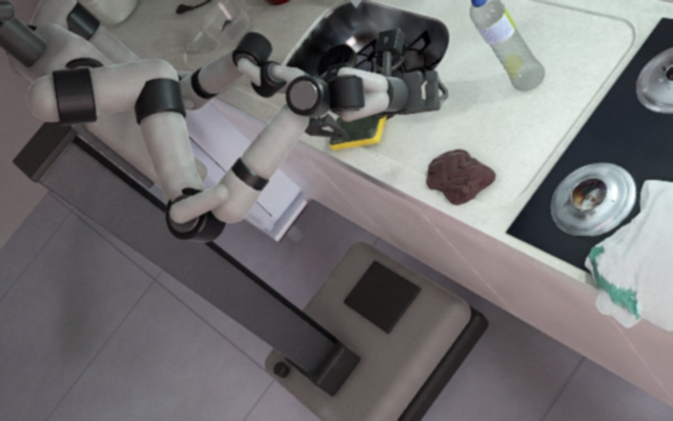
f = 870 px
Less than 81 centimetres from the camera: is that where the clear bottle at (x=493, y=14) is? Answer yes or no.
no
Does the brown cloth at (x=474, y=175) lie farther from the camera than the clear dish at (x=210, y=23)? Answer yes or no.
no
Give me the range from the camera to point (x=444, y=320). No need to be exact. Spell it out.
two hundred twenty-three centimetres
Which sits in front relative to the camera, point (x=433, y=352) or point (x=590, y=326)?
point (x=590, y=326)
What's the 3D distance the clear dish at (x=210, y=23) to the brown cloth at (x=474, y=175)? No need to be exact. Spell it out.
one hundred seven centimetres
Please tell me the depth of point (x=554, y=283) as seen from the camera. No need to be exact. Spell it out.
one hundred fifty-eight centimetres
Under 300 centimetres from the camera, point (x=634, y=372)? Answer yes or no.
yes
Give me the range from the camera to point (x=529, y=207). No need to be exact. Spell it out.
one hundred forty-six centimetres
